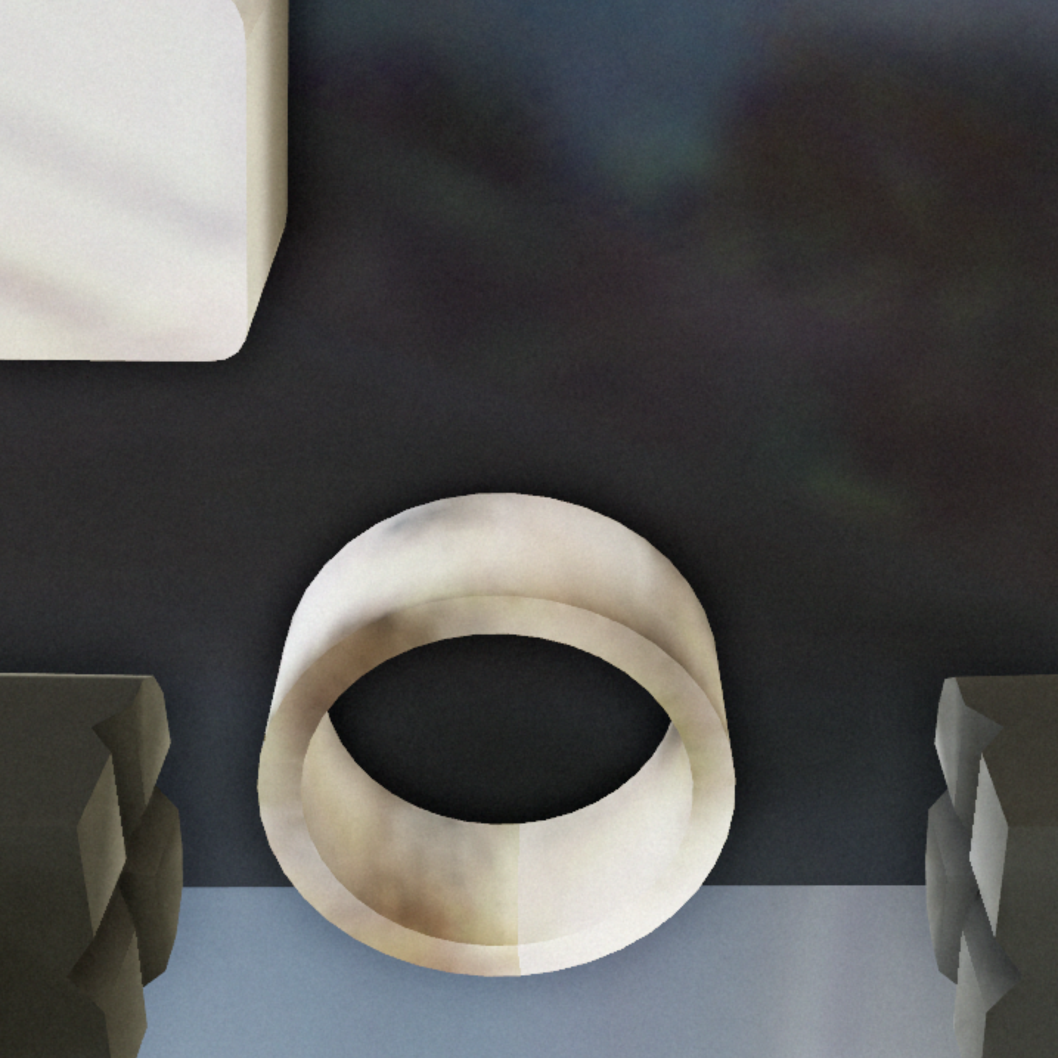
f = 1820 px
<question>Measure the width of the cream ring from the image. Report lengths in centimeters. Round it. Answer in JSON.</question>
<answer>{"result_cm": 3}</answer>
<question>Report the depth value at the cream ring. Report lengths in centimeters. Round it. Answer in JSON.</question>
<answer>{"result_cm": 11}</answer>
